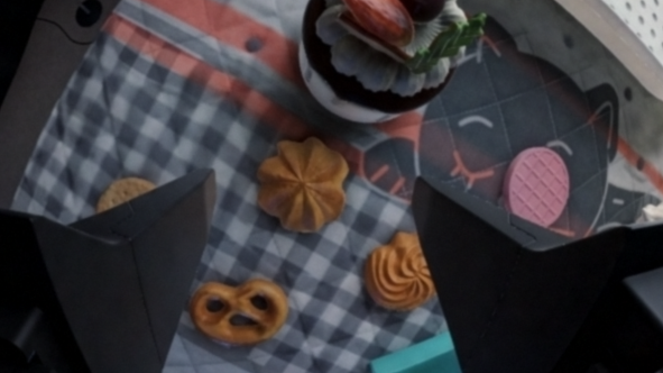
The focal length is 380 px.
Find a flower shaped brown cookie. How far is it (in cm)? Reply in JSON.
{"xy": [314, 192], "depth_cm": 16.6}
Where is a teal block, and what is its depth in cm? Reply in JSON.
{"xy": [417, 369], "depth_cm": 15.5}
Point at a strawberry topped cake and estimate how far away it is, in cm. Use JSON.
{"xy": [377, 51], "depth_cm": 12.7}
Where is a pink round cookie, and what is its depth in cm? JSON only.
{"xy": [530, 173], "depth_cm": 17.0}
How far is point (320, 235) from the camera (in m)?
0.179
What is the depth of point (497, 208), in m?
0.076
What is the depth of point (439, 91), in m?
0.139
